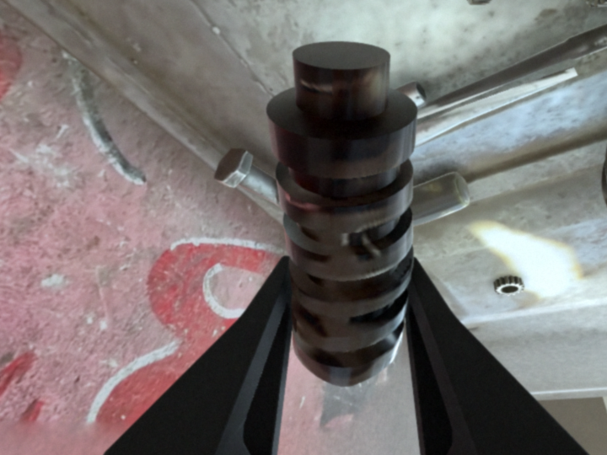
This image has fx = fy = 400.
What is the distance between the camera and the shift drum at (357, 222) in centimeters? No need to be exact. Format: JSON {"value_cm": 9}
I need the depth offset of point (270, 176) relative to point (282, 361), please. (in centimeters) No need to be exact. Format: JSON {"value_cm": 20}
Report the depth value at point (486, 366). (in centimeters) No need to be exact. Format: JSON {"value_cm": 8}
Which of point (226, 415) or point (410, 252) is the shorter distance from the camera? Format: JSON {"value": "point (226, 415)"}
Please tell me the depth of point (386, 274) as seen from the camera. (in centimeters) No need to be exact. Format: JSON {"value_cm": 11}
Find the real distance, not the image one, between point (226, 415) and the shift drum at (357, 222). (in centimeters) No need to be exact. Format: JSON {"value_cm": 5}
